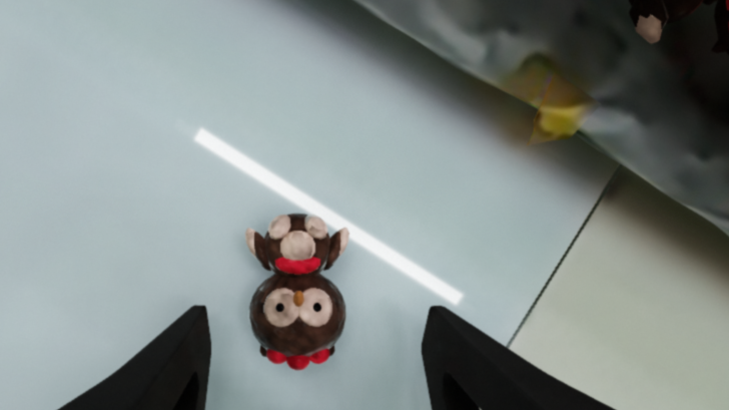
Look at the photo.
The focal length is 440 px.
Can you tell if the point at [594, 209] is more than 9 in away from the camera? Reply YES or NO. NO
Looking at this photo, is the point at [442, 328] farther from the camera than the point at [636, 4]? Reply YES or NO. NO
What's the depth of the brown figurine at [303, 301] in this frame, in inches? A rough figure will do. 4 in
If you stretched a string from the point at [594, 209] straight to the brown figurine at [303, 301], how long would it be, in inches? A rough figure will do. 3 in
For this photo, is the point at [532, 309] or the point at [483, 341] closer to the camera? The point at [483, 341]
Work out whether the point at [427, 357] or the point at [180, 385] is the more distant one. The point at [427, 357]
